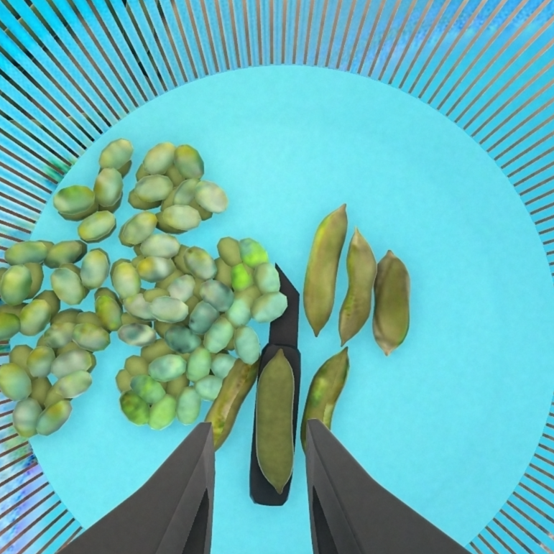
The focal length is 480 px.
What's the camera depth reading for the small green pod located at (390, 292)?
17.7 centimeters

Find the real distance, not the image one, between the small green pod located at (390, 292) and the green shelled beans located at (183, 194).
8.3 centimeters

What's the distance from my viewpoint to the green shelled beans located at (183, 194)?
17.5 centimeters

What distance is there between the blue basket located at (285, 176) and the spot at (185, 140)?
4.1 centimeters

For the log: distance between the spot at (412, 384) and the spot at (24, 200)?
15.7 centimeters

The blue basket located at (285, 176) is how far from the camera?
18.7 centimeters

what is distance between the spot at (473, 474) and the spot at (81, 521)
14.7 centimeters

